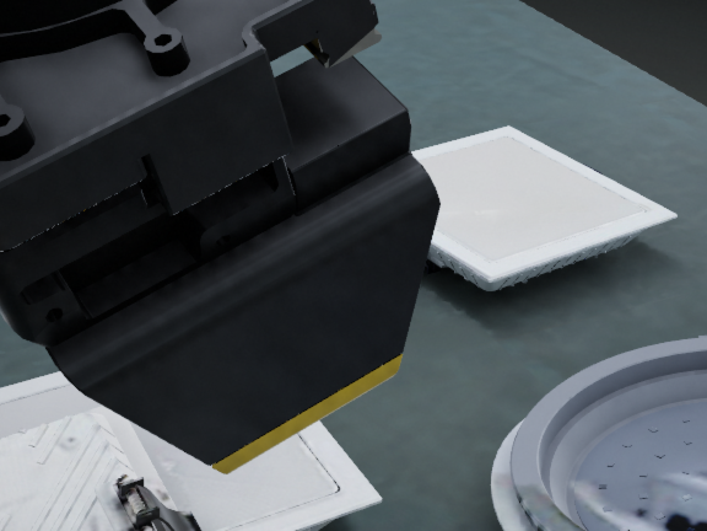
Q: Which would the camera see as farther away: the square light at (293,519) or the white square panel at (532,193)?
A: the white square panel
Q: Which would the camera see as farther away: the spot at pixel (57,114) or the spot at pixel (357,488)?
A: the spot at pixel (357,488)
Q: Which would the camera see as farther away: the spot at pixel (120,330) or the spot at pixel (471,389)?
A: the spot at pixel (471,389)
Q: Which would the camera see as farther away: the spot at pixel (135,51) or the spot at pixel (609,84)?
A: the spot at pixel (609,84)
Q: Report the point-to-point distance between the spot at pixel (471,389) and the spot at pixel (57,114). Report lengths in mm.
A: 544 millimeters
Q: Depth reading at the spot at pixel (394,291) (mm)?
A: 219 millimeters
